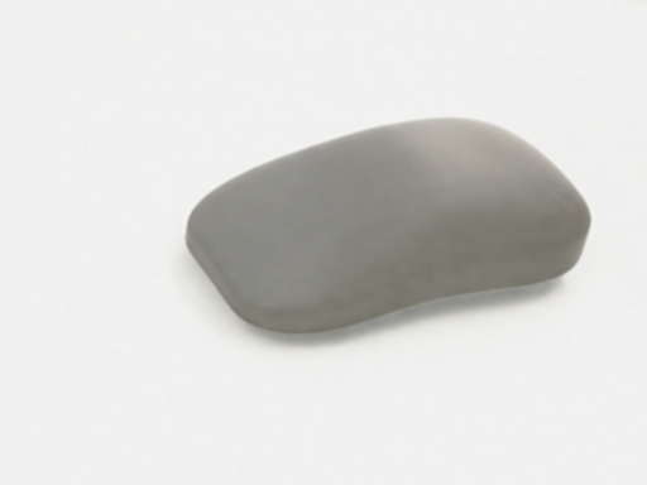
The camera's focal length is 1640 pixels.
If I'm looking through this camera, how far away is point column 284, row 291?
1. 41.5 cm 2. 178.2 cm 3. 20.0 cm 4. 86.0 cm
1.
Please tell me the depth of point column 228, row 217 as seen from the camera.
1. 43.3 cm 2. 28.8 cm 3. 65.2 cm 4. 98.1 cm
1.
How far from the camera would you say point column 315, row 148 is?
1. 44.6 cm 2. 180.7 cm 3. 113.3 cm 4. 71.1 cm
1.
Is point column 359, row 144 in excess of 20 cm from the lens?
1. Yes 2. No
1.
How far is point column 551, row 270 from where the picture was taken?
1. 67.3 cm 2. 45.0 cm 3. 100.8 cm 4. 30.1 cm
2.
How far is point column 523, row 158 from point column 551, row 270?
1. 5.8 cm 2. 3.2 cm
2.
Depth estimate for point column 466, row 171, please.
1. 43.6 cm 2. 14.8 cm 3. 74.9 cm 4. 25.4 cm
1.
